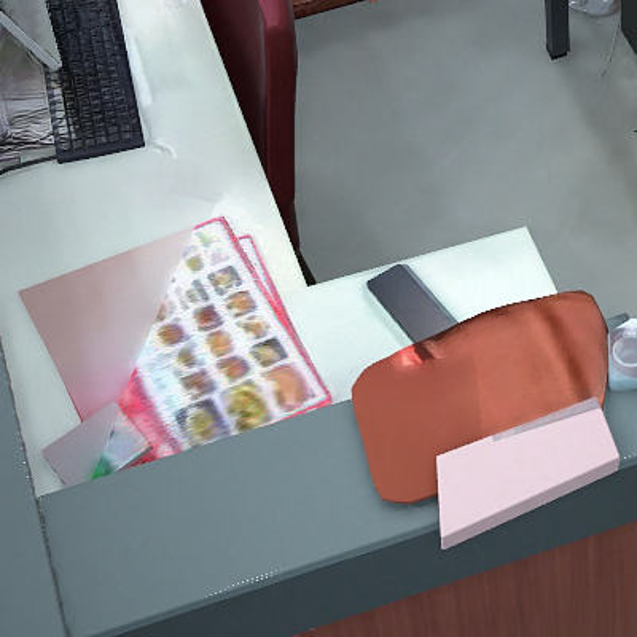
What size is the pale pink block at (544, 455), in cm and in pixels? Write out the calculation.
Physical span ≈ 22.9 cm
Edge pixels: (439, 503), (608, 427)
Span in pixels = √((608 - 439)² + (503 - 427)²) = 185 px
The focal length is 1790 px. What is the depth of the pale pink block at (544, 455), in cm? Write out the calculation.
Depth = focal length · physical span / span in pixels = 1790 · 22.9 / 185 = 221.6 cm
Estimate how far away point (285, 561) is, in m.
2.148
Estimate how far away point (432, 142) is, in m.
4.019
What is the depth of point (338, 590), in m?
2.229
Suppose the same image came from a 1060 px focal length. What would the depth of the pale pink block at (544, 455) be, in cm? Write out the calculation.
Depth = focal length · physical span / span in pixels = 1060 · 22.9 / 185 = 131.2 cm
